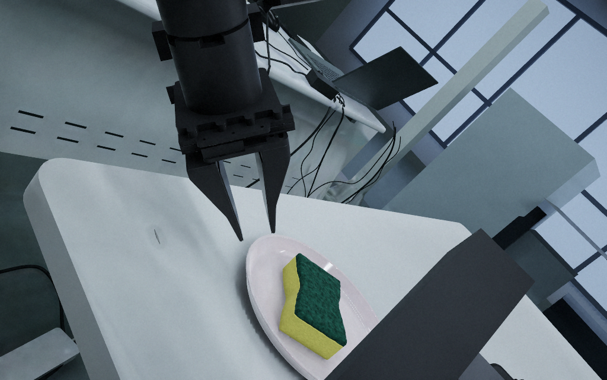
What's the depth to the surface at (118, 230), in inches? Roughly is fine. Approx. 15 in
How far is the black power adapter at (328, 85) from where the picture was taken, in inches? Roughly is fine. Approx. 47 in
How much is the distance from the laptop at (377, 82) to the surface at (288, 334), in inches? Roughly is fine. Approx. 44 in
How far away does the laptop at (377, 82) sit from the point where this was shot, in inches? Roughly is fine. Approx. 56 in
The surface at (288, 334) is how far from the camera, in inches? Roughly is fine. Approx. 16 in
